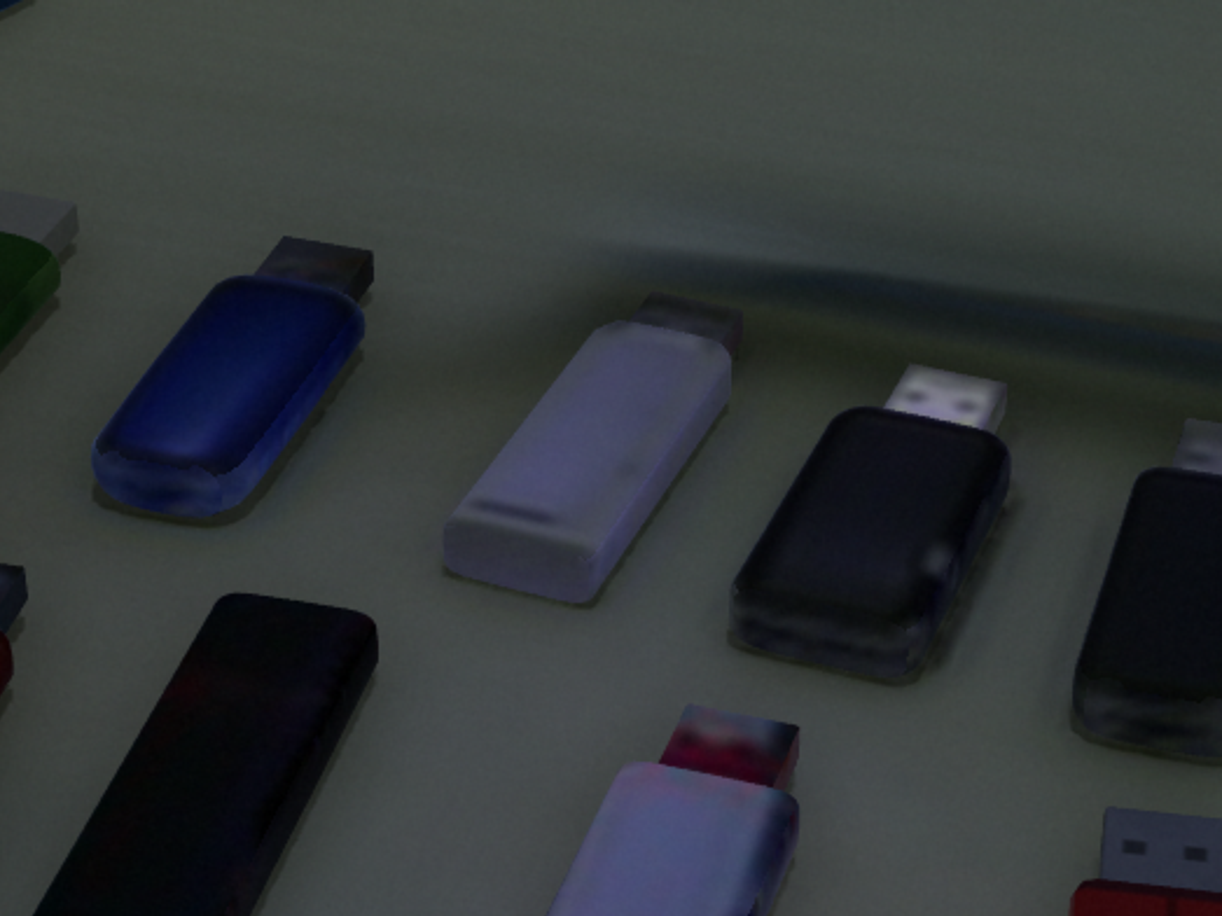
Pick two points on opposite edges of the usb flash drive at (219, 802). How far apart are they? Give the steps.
Physical span ≈ 1.9 cm
Endpoints: (126, 755), (289, 838)
Apparent span = √((289 − 126)² + (838 − 755)²) = 183 px
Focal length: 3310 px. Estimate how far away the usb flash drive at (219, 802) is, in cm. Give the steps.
Depth = focal length × physical span / apparent span = 3310 × 1.9 / 183 = 34.4 cm
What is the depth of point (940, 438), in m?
0.372
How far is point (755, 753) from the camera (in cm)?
33.0
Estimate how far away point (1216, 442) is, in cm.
37.5
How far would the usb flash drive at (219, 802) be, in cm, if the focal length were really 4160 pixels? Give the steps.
Depth = focal length × physical span / apparent span = 4160 × 1.9 / 183 = 43.2 cm
